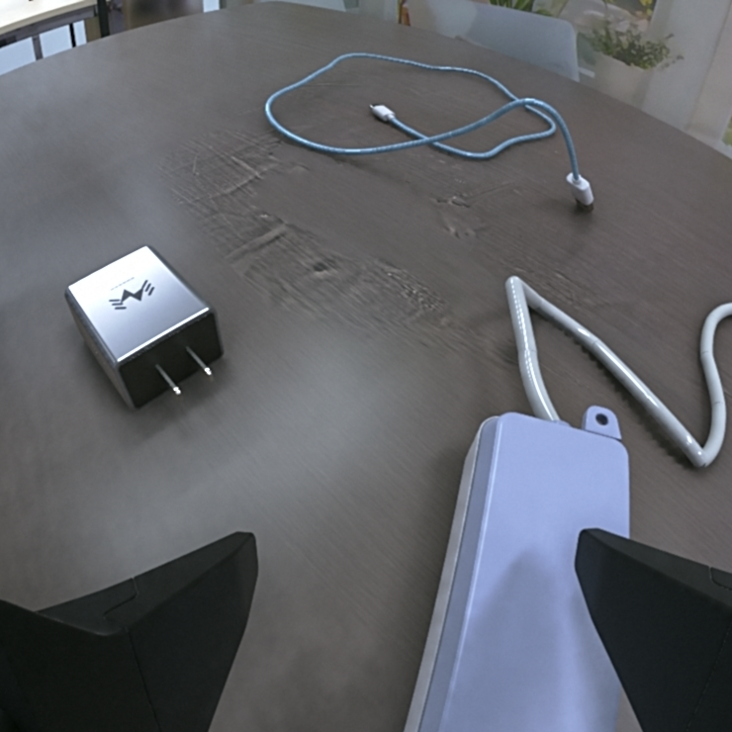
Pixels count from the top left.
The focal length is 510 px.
> To center the gripper on the light blue usb charging cable seen at (581, 197), go left or right?
right
> Is the power strip cord seen at (531, 374) less than 10 cm from the gripper's fingertips?
yes
> In this image, is the silver charger adapter seen at (161, 313) less than 9 cm from the tips of the fingers?
no
> How far ahead of your fingertips is the light blue usb charging cable seen at (581, 197), counting only the way the gripper faces? Report lengths in cm.
19.3 cm
> The gripper should point straight at point (168, 183). How far must it move in each in-plane direction? Report lengths in cm.
left 13.5 cm, then up 12.6 cm
> find the forward offset of point (168, 183) from the fingertips along the approach axis
Report lengths in cm.
18.6 cm
